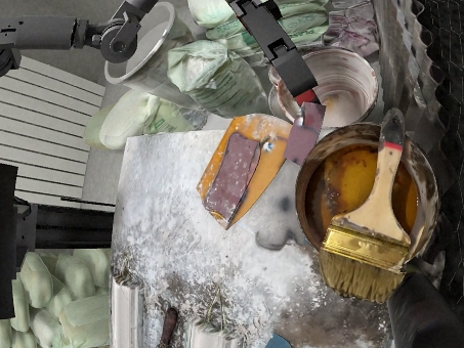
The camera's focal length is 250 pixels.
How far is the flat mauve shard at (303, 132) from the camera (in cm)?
41.4
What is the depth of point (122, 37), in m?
0.357
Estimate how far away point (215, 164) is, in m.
0.455
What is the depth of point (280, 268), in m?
0.381
